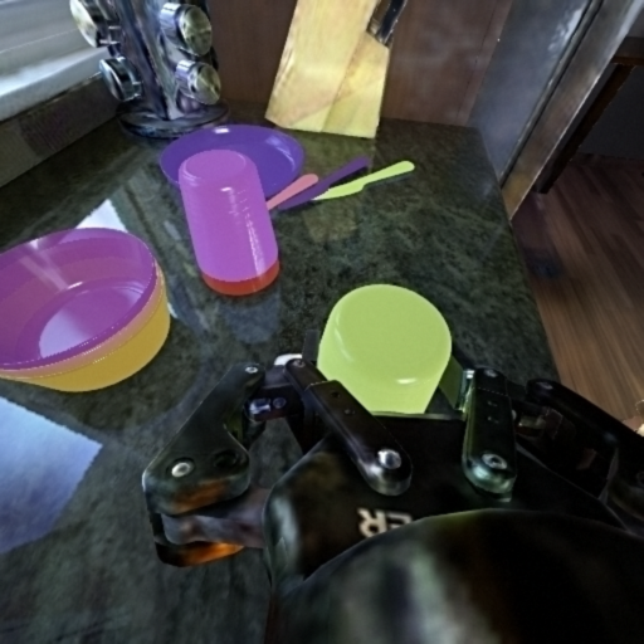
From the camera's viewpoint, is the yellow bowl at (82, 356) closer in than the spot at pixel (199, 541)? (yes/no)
no
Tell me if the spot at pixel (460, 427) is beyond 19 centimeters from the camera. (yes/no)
no
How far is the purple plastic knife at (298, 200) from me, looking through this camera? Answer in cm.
36.4
